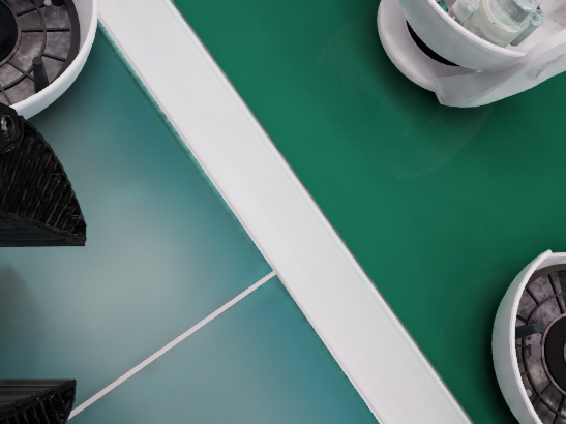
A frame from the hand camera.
Horizontally, pixel [465, 228] is offset from the gripper to the right.
Projected onto the approach axis, the distance from the fingertips to pixel [465, 228] comes to 18.7 cm.
In gripper coordinates, the vertical delta from the gripper's pointing axis to pixel [465, 228] is 4.4 cm up.
